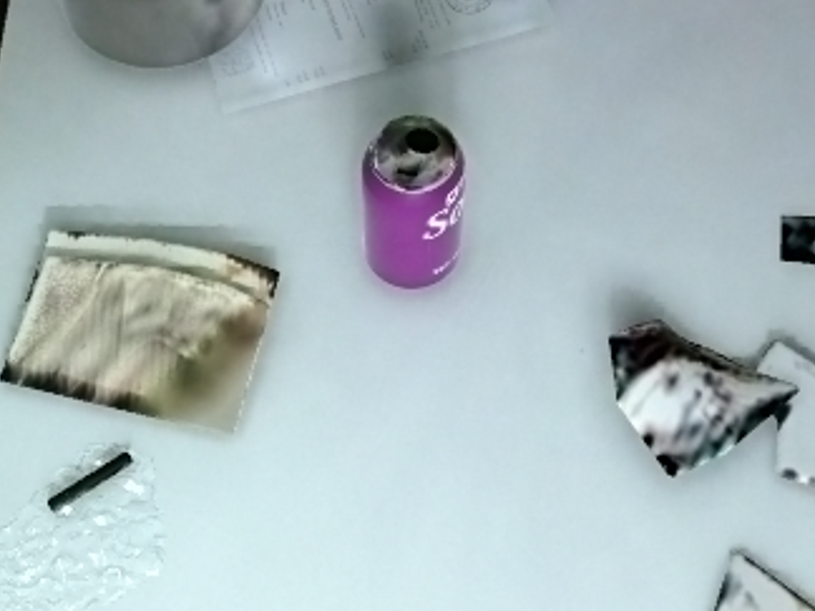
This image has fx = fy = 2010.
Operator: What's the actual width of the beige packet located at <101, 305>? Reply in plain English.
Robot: 0.16 m
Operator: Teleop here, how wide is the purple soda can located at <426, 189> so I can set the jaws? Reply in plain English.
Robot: About 0.06 m.
